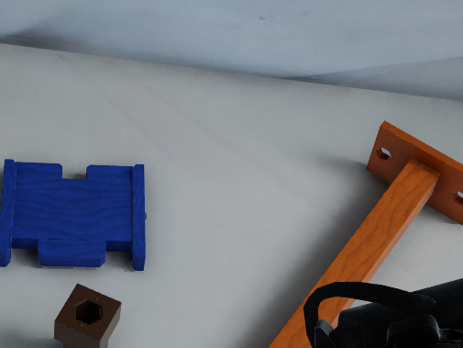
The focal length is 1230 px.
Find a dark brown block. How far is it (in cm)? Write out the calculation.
Pixel: (81, 341)
Opposite edges: (55, 318), (108, 340)
Size in pixels = √((108 - 55)² + (340 - 318)²) = 57 px
Actual size ≈ 3.1 cm
Distance = focal length · actual size / size in pixels = 1230 · 3.1 / 57 = 66.9 cm
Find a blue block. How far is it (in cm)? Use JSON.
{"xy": [75, 228], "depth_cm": 71.6}
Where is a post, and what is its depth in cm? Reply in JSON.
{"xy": [366, 253], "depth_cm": 70.6}
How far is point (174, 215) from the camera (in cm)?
74.8
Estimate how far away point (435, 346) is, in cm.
32.9
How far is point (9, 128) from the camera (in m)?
0.777
